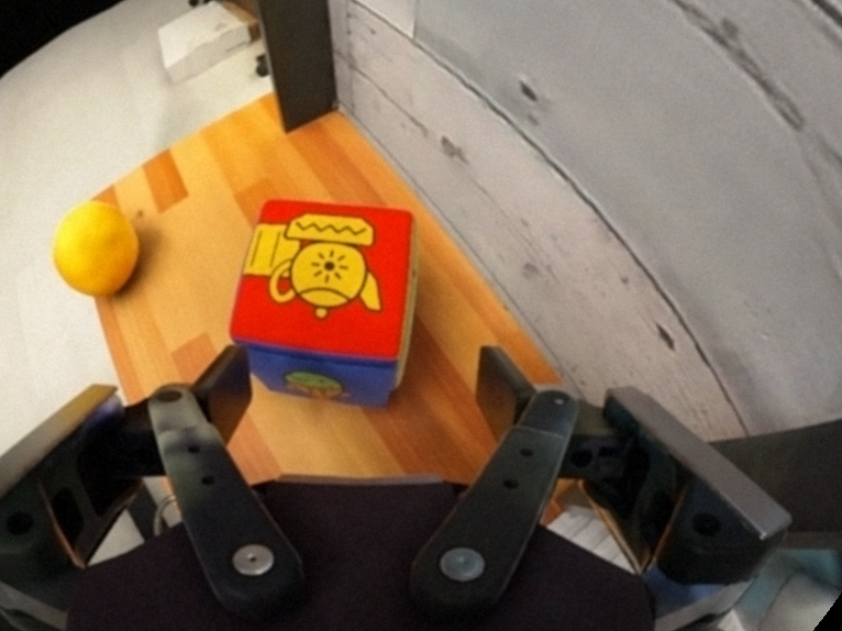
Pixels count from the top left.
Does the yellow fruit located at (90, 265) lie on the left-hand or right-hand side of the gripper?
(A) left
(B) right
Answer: A
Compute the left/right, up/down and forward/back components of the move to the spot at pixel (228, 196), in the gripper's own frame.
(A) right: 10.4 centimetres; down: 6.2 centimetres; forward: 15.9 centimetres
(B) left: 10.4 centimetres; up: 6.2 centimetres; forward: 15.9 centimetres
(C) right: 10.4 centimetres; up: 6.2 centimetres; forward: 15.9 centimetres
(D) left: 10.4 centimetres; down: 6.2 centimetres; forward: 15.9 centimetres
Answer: B
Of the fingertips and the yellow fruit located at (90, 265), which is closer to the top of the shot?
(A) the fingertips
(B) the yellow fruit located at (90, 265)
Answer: B
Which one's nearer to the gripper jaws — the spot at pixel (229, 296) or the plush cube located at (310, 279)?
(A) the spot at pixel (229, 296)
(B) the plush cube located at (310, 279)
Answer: B
